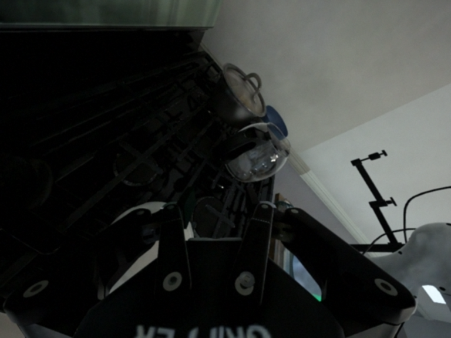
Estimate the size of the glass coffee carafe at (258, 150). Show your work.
Physical span ≈ 17.9 cm
Edges: (227, 169), (284, 135)
Apparent span = √((284 − 227)² + (169 − 135)²) = 66 px
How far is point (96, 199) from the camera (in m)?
0.194
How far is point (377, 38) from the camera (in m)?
0.471
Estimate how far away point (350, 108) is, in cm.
62.0
